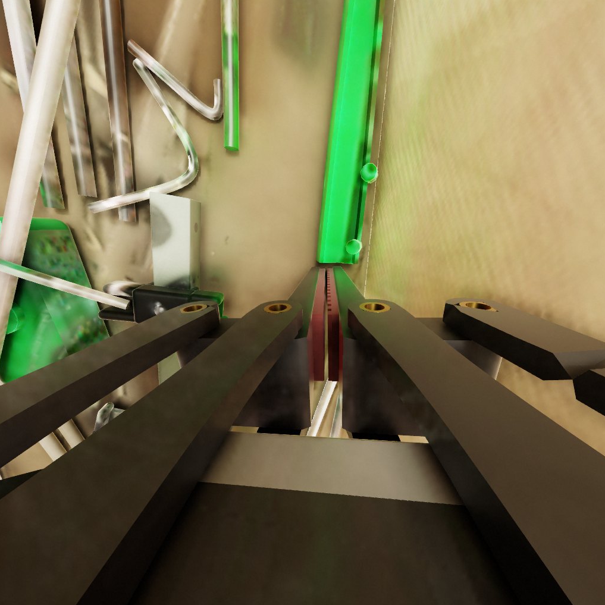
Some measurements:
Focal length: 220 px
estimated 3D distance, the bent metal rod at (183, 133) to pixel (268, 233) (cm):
5.3
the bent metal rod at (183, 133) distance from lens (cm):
9.3
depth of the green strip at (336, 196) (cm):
10.6
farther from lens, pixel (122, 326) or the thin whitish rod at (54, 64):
pixel (122, 326)
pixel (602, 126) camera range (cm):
3.8
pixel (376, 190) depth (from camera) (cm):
11.7
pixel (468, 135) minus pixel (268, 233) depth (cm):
-5.2
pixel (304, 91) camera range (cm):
9.7
